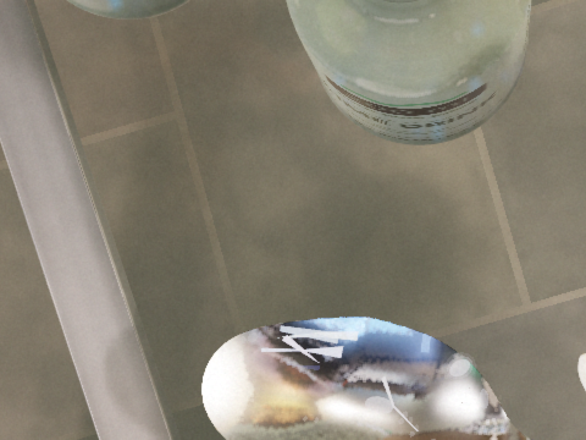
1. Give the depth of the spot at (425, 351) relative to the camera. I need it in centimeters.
55.6
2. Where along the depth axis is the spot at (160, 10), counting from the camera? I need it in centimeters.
55.8
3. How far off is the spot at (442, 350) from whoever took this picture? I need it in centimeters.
55.5
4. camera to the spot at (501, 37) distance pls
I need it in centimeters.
46.4
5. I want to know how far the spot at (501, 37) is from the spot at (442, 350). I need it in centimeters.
11.2
